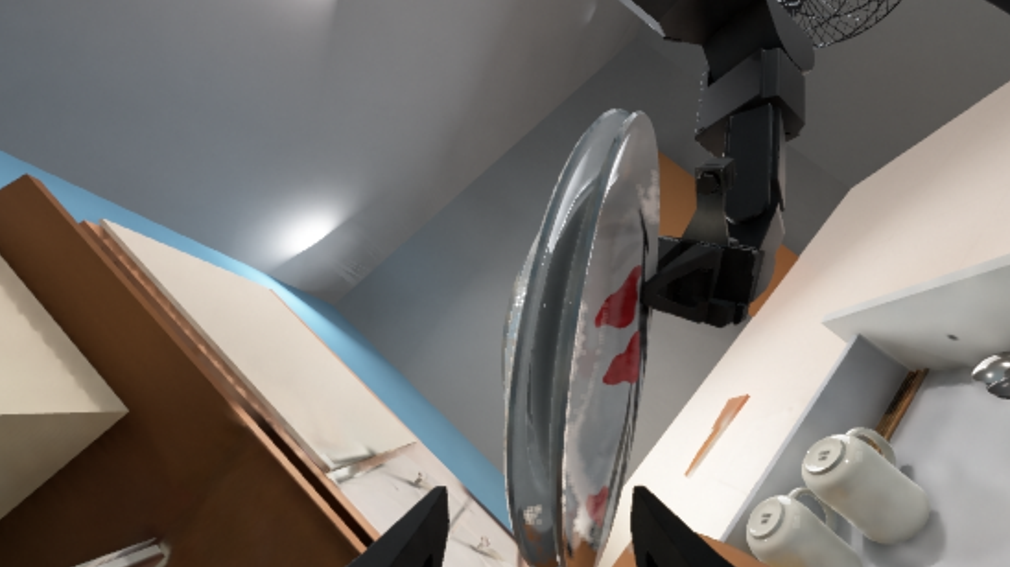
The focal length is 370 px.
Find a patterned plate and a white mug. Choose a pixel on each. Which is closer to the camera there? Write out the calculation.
Patterned plate: pixel (579, 466), depth ≈ 20.8 cm
White mug: pixel (894, 501), depth ≈ 39.1 cm
Compare the depths: 20.8 < 39.1
Closer: patterned plate
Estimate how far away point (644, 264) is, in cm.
27.4
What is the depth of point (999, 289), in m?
0.387
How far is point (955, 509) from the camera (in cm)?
37.3
